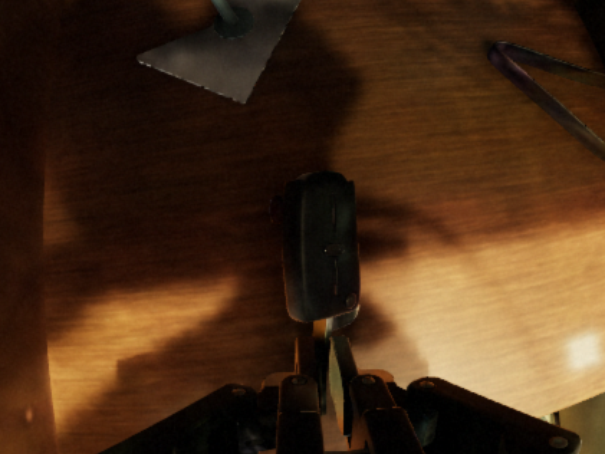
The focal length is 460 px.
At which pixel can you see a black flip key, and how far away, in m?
(321, 286), 0.175 m

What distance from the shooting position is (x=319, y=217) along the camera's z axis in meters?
0.17

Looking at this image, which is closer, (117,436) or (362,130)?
(117,436)

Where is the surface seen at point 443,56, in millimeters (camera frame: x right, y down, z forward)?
(78, -92, 232)

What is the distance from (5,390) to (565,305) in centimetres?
25.1

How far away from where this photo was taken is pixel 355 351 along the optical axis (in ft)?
0.64

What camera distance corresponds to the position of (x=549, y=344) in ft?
0.65

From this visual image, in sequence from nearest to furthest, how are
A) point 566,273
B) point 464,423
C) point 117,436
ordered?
point 464,423
point 117,436
point 566,273

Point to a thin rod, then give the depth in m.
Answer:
[229,29], 0.226 m

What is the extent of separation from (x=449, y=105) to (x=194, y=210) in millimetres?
138

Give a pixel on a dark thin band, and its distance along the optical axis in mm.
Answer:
(545, 99), 219 mm

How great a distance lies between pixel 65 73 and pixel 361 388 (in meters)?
0.22

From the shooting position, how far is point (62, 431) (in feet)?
0.59

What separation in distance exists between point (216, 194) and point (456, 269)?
0.380ft

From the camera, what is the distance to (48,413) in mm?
176

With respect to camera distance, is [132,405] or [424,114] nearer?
[132,405]

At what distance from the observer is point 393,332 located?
0.20 metres

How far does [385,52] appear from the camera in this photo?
0.23 m

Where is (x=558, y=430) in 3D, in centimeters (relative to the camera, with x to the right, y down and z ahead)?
(7.1, 5.8, 10.7)

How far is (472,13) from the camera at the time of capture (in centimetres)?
24.0
